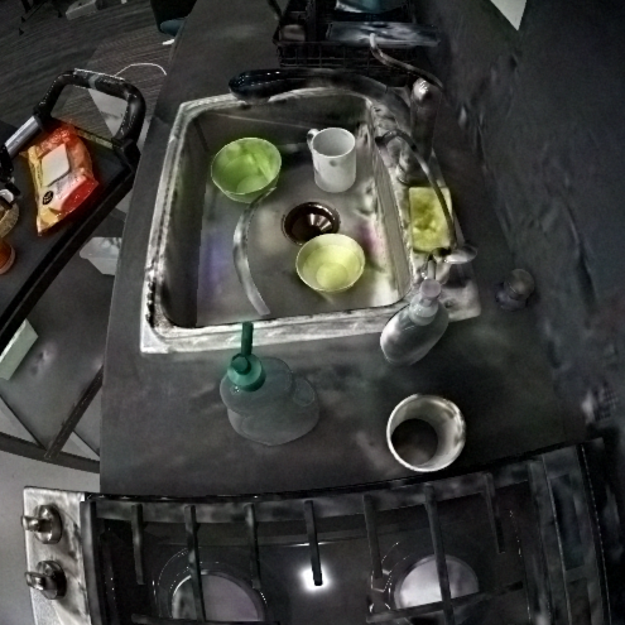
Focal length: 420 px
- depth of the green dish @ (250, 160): 80.6 centimeters
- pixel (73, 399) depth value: 90.7 centimeters
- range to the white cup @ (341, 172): 74.4 centimeters
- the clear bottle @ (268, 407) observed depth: 33.9 centimeters
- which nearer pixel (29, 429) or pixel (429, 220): pixel (429, 220)
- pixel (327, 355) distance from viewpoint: 53.3 centimeters
